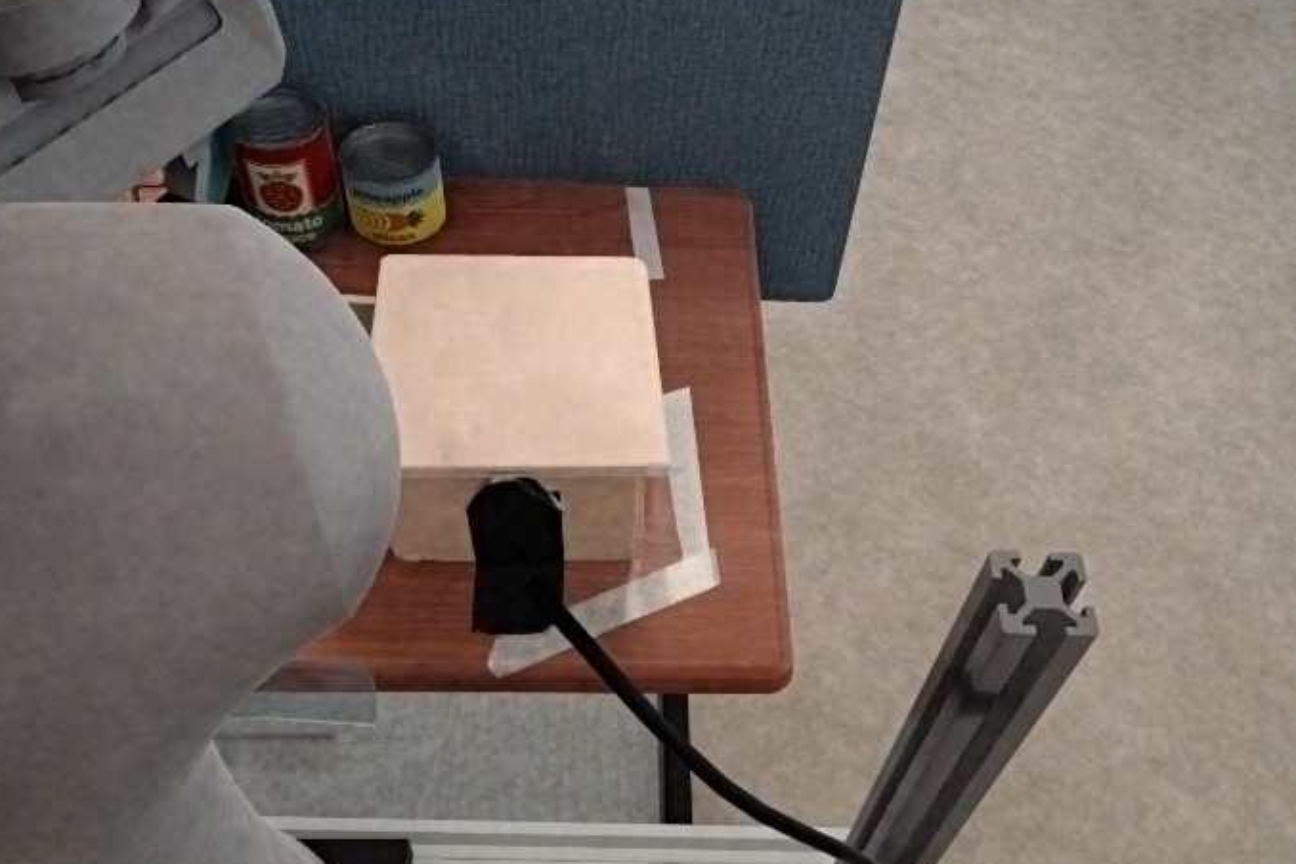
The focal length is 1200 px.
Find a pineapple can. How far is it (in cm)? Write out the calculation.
Position in the image: (404, 174)
Opposite edges: (384, 122), (400, 246)
Apparent span = sqrt((400 - 384)**2 + (246 - 122)**2) = 125 px
Physical span ~ 8.2 cm
Depth = focal length * physical span / apparent span = 1200 * 8.2 / 125 = 78.7 cm
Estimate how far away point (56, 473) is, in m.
0.20
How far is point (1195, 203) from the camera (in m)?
1.93
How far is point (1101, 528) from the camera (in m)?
1.54
